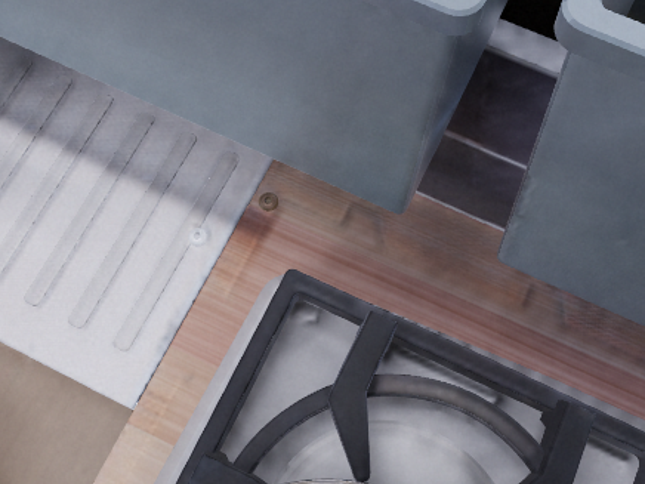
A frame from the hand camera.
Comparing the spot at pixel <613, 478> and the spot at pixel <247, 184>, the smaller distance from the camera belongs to the spot at pixel <613, 478>.
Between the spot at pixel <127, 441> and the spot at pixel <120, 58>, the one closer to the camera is the spot at pixel <120, 58>.
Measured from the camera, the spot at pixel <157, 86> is 213 mm away.
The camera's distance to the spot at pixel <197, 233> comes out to 268 mm.
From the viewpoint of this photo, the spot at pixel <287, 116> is 186 mm away.
